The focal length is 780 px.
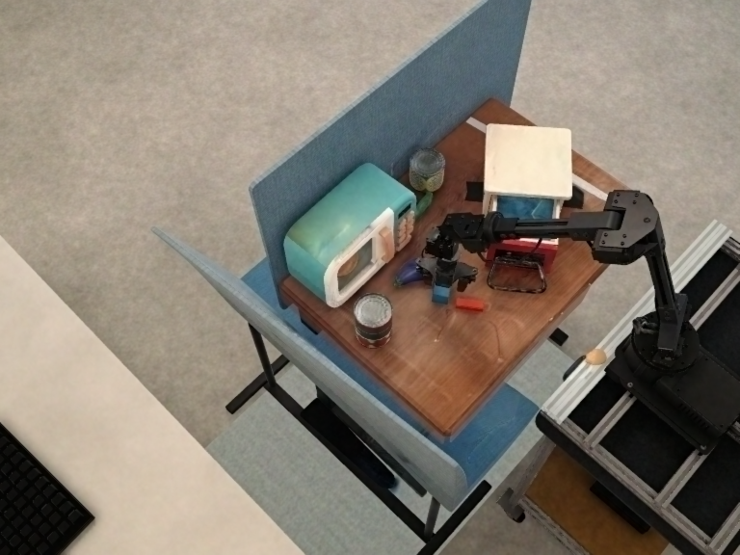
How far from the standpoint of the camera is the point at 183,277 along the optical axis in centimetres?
216.9

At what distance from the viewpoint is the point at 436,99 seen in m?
1.414

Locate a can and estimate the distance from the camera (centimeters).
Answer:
[420,175], 143.6 centimeters

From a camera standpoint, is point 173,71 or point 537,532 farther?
point 173,71

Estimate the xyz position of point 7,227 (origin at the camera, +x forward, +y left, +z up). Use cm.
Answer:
(226.0, 104.6, 14.3)

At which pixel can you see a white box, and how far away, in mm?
[515, 155], 1389 mm

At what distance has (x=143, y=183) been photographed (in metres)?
2.326

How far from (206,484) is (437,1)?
2005 millimetres

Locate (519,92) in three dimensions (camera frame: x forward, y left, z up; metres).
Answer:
(2.465, -0.471, 0.580)

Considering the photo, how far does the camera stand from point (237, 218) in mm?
2260

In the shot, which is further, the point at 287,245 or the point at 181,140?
the point at 181,140

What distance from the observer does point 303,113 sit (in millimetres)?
2443

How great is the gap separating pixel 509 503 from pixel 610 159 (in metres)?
1.106

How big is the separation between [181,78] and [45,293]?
1.364 metres

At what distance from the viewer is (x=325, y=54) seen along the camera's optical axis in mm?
2560

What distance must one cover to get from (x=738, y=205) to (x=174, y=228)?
5.303ft

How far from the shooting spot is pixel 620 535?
165.6cm

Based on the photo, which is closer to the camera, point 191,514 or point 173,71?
point 191,514

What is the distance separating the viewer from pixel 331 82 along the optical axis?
8.207 feet
